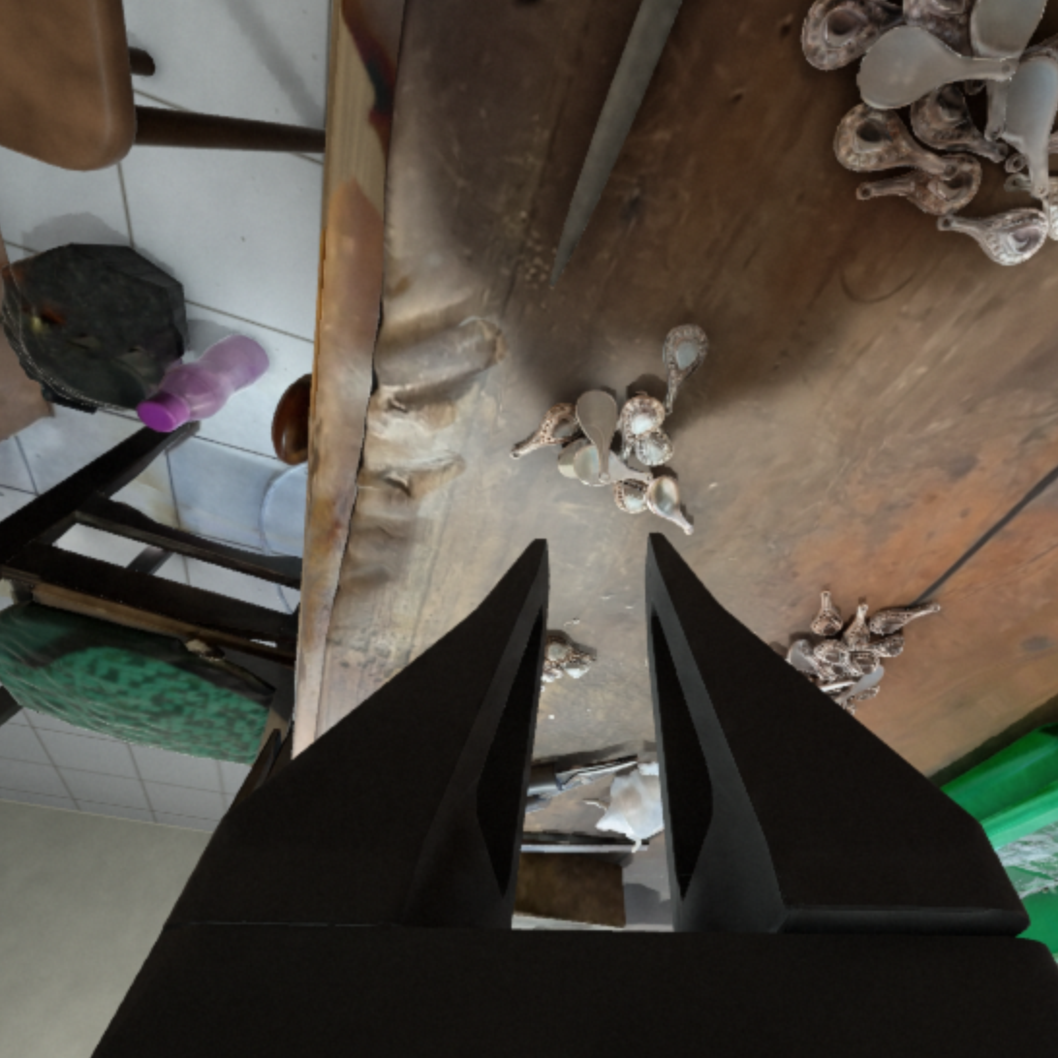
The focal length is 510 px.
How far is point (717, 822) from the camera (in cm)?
5.6
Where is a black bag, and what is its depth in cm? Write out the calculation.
Position in the image: (124, 314)
Edges: (90, 244), (101, 408)
Apparent size = sqrt((101 - 90)**2 + (408 - 244)**2) = 164 px
Actual size ~ 27.8 cm
Depth = focal length * actual size / apparent size = 510 * 27.8 / 164 = 86.5 cm
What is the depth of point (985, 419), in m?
0.131
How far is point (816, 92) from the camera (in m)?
0.092
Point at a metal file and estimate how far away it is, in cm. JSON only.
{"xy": [650, 41], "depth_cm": 8.5}
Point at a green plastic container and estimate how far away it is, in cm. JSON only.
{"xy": [1006, 795], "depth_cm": 21.5}
